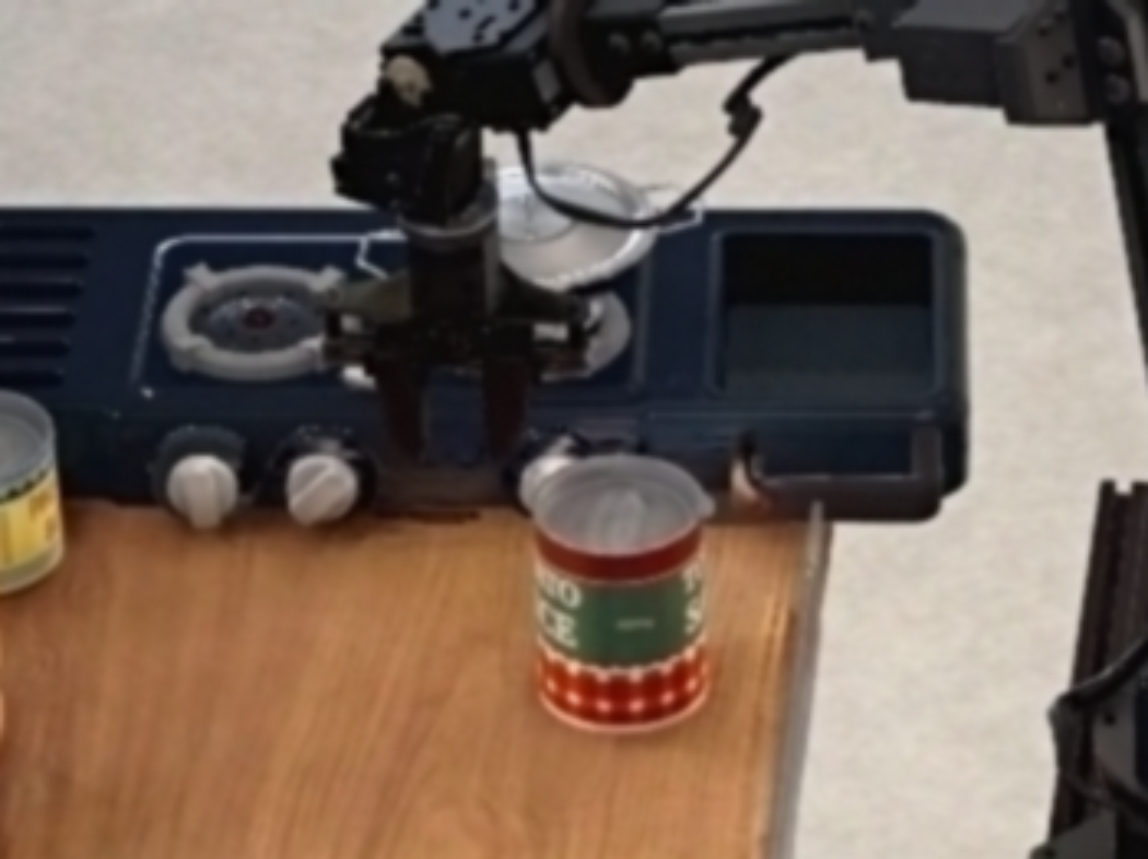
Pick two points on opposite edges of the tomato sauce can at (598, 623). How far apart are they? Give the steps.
Real span ≈ 6.3 cm
Edge pixels: (538, 625), (704, 621)
Span in pixels = √((704 - 538)² + (625 - 621)²) = 166 px
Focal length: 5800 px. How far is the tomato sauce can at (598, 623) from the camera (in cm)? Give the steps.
Depth = focal length · real span / span in pixels = 5800 · 6.3 / 166 = 220.1 cm
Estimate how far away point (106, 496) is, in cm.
233.4
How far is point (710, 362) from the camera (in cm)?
234.2
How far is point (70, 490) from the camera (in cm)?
233.3
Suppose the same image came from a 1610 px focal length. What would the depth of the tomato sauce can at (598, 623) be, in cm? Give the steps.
Depth = focal length · real span / span in pixels = 1610 · 6.3 / 166 = 61.1 cm
